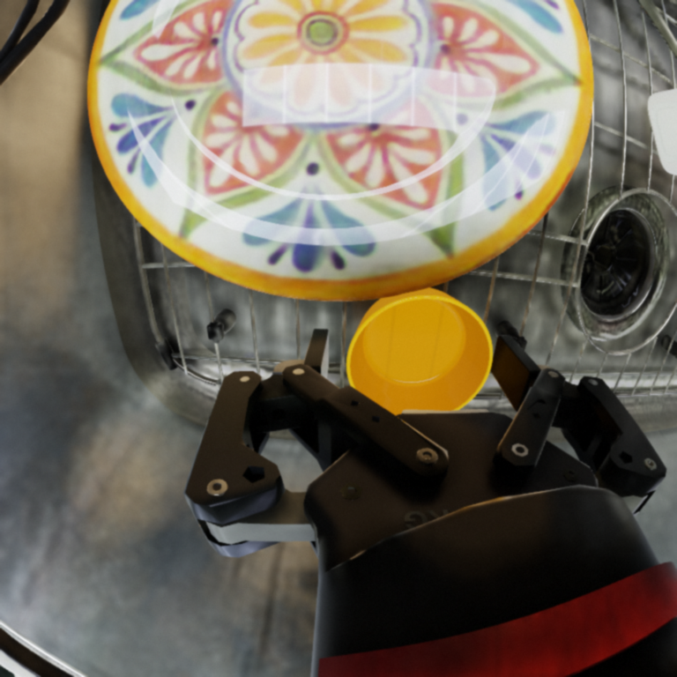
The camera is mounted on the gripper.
| the sink grid at 502,330 depth (millimetres) | 195 |
| jaws-to-spot at pixel 600,72 translation (millimetres; use signs: + is right and up and forward) | (+130, +179, +29) |
| claw tip to the spot at pixel 134,264 distance (millimetres) | 177 |
| fingertips → the spot at pixel 542,345 (millimetres) | 115 |
